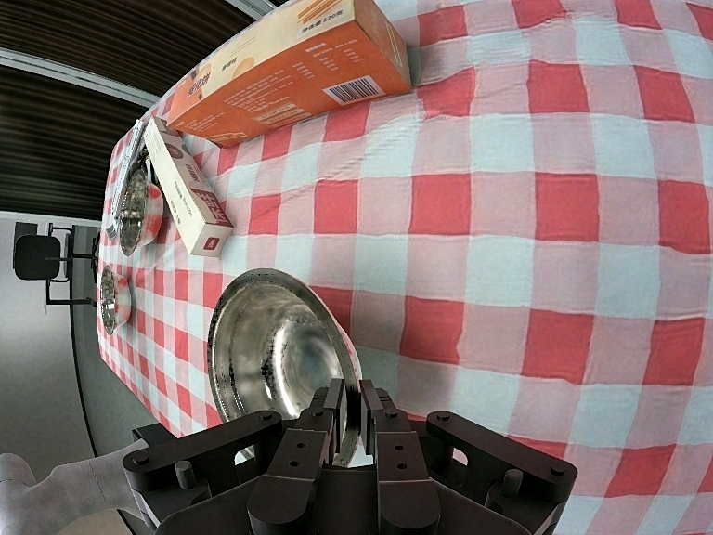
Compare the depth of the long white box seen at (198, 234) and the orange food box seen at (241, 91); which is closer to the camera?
orange food box

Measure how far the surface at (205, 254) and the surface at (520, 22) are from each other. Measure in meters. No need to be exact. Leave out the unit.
0.35

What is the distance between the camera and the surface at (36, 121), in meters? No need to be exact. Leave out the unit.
0.45

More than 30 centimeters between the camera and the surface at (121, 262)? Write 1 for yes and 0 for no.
1

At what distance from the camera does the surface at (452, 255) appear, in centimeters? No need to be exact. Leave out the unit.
19

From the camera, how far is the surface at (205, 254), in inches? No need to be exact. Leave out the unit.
11

